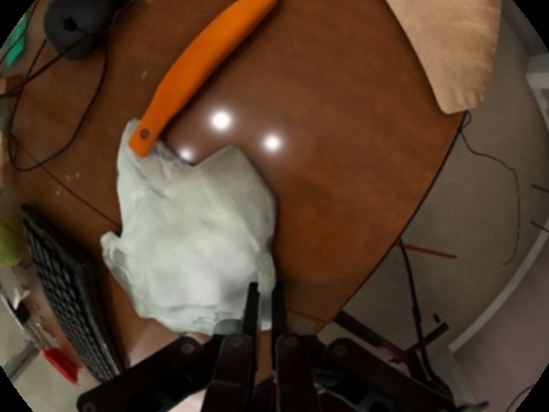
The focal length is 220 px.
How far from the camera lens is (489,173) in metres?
0.771

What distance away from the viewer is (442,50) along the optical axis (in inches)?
2.75

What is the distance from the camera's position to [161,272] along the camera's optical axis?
0.118m

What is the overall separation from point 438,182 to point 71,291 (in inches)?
47.15

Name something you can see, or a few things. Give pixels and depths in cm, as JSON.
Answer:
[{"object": "black keyboard", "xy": [70, 299], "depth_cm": 12.3}, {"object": "white crumpled cloth", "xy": [180, 237], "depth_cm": 10.8}, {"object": "thick black cord", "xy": [438, 383], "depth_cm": 14.3}, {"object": "orange-handled spatula", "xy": [232, 35], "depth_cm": 7.2}]

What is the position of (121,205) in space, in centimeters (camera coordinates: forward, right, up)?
(10.8, -9.1, 0.0)

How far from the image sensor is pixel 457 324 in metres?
1.108

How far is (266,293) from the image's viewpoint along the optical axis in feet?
0.338

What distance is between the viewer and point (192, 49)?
74mm

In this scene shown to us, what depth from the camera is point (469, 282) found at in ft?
3.226

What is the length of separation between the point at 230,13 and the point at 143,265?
148mm

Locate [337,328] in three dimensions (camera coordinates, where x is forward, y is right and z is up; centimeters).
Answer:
(113.1, 38.3, -73.9)

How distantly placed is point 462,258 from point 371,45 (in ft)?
4.694

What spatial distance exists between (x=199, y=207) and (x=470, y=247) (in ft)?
4.815

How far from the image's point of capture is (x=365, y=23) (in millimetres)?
74

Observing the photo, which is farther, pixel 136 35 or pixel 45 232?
pixel 45 232

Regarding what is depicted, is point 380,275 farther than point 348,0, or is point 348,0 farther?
point 380,275

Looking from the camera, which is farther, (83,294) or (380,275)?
(380,275)
